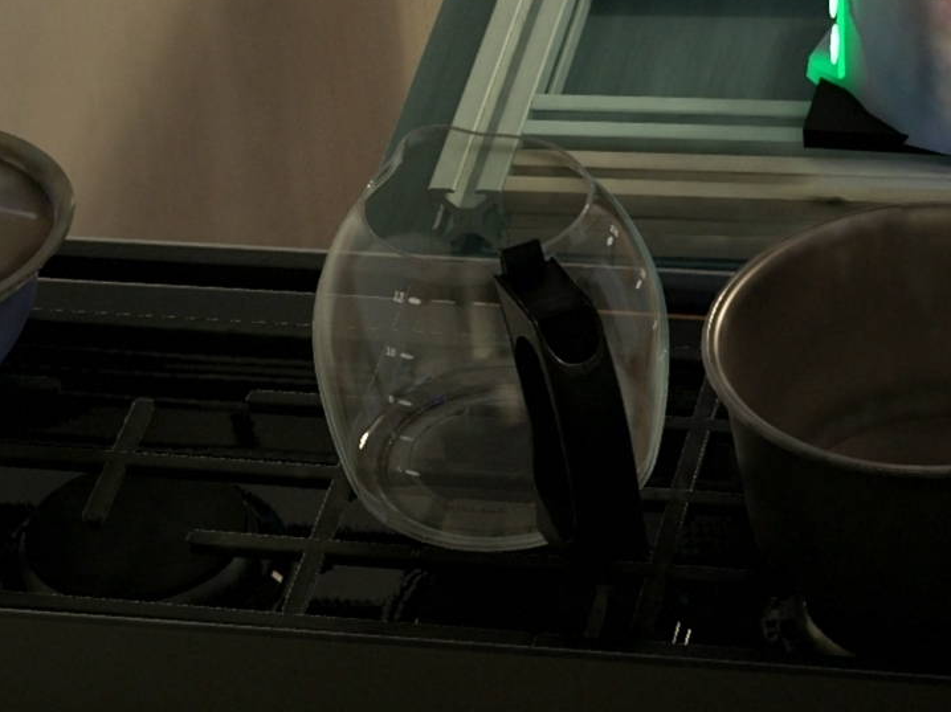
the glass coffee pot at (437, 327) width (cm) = 15
